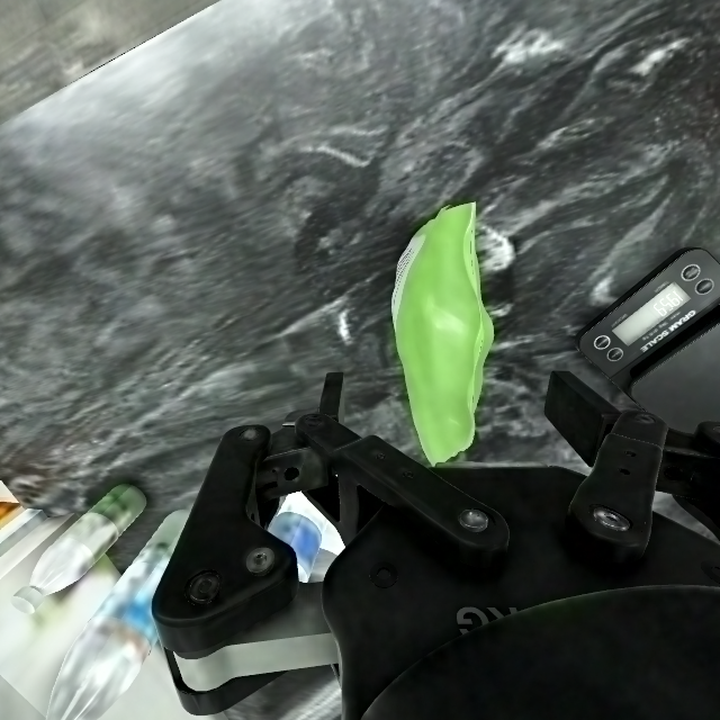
From where the camera stands, is the spot at pixel 187,545 or the small bottle located at 61,566 closer? Use a full sentence. -> Between the spot at pixel 187,545 and the small bottle located at 61,566, the one more in the foreground is the spot at pixel 187,545.
Depth of the green snack bag located at 444,356 from the viewer? Use a full sentence. -> The z-distance from the camera to the green snack bag located at 444,356 is 205 millimeters.
Tell me how far into the scene the spot at pixel 441,399 sits, measured from the camera. Use a full sentence. -> The spot at pixel 441,399 appears at a camera distance of 219 millimeters.
Which one is less deep in the scene, the spot at pixel 383,512 or the spot at pixel 303,431? Use a full sentence. -> Comparing the spot at pixel 383,512 with the spot at pixel 303,431, the nearer to the camera is the spot at pixel 383,512.
For this image, determine the depth of the spot at pixel 333,623. Use a full sentence. -> From where the picture was taken, the spot at pixel 333,623 is about 62 millimeters away.
Estimate, in the real 3D scene, the distance from the small bottle located at 61,566 to the green snack bag located at 444,356. Use a full sentence. -> A string stretched from the small bottle located at 61,566 to the green snack bag located at 444,356 would measure 534 millimeters.
Work out how far the spot at pixel 492,497 is from the camera's viewpoint. Use a full sentence. -> The distance between the lens and the spot at pixel 492,497 is 84 millimeters.
how far apart the spot at pixel 187,545 and the spot at pixel 333,623
Use a full sentence. -> The actual distance between the spot at pixel 187,545 and the spot at pixel 333,623 is close to 31 millimeters.
